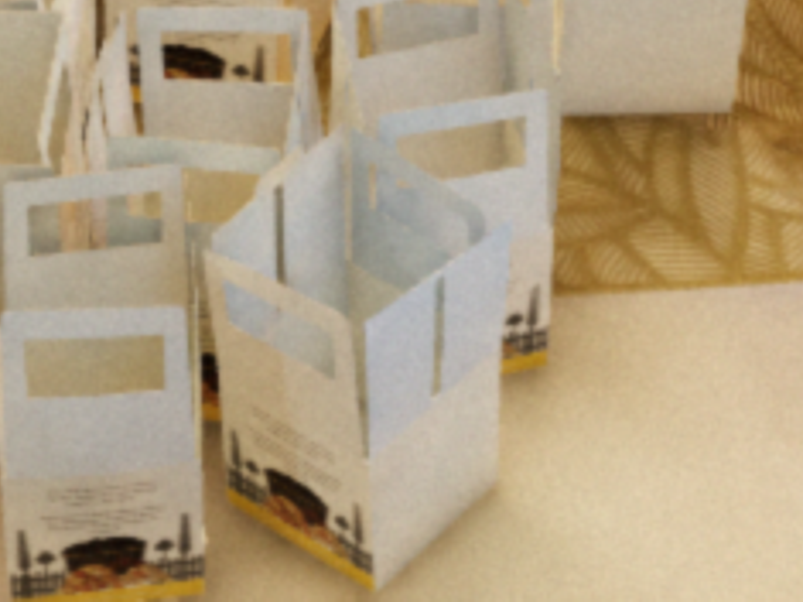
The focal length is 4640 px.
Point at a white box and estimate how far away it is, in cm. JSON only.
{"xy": [408, 330], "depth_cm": 230.0}
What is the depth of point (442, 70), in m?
2.50
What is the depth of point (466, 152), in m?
2.54
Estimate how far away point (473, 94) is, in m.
2.52
